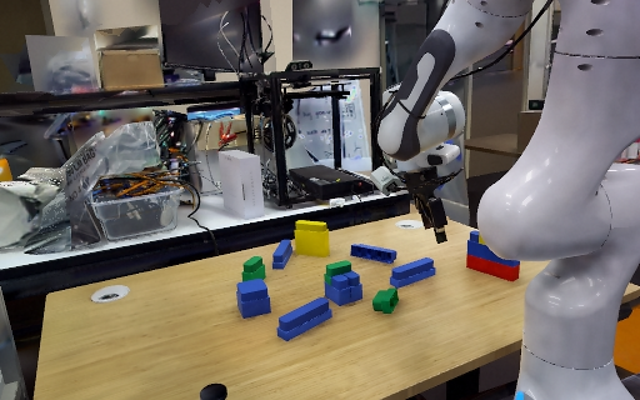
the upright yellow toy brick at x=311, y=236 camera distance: 1.31 metres
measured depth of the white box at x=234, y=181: 1.58 metres
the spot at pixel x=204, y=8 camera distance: 1.92 metres
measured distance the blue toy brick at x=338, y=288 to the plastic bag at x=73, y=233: 0.82 metres
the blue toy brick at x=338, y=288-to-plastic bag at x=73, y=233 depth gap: 0.30 metres
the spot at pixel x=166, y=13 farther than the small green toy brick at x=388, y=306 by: 0.84 metres
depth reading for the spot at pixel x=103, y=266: 1.36 metres
